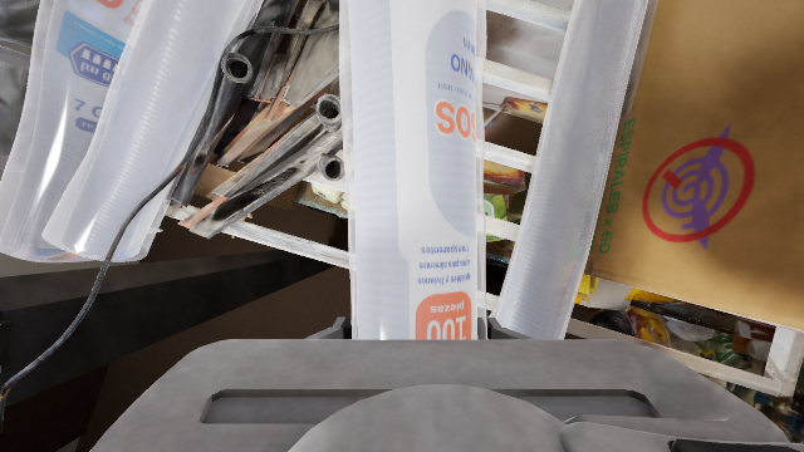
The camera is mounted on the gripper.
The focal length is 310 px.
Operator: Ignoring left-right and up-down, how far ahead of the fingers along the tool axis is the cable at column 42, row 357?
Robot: ~0.093m
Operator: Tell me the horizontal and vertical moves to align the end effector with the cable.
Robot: left by 0.351m; down by 0.072m
